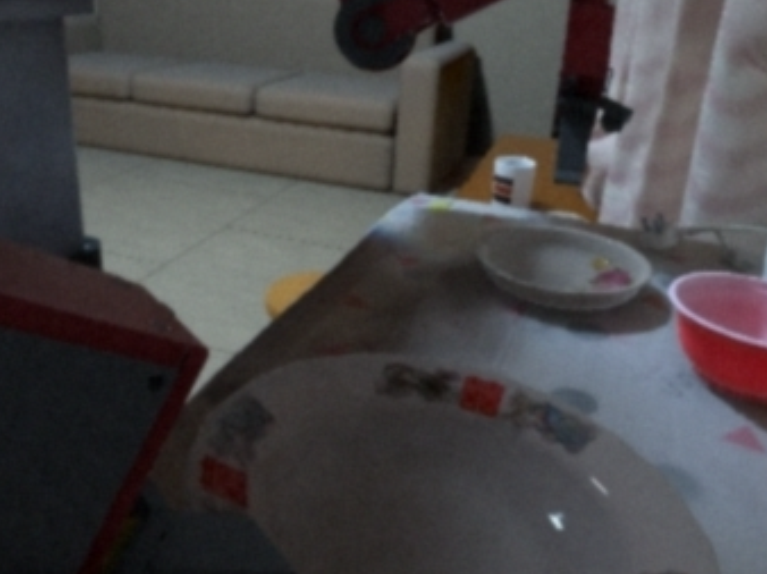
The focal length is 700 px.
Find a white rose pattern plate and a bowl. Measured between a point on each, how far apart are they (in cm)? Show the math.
White rose pattern plate: pixel (518, 248), depth: about 69.7 cm
Bowl: pixel (754, 348), depth: about 44.6 cm
Difference in the image plane: about 10.0 cm
Depth difference = 69.7 - 44.6 = 25.1 cm
Distance = sqrt(difference in the image plane^2 + depth difference^2) = sqrt(10.0^2 + 25.1^2) = 27.0 cm
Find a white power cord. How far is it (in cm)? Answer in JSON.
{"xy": [668, 237], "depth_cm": 71.0}
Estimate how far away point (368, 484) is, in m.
0.32
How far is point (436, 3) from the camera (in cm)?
79.3
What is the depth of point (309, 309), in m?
0.58
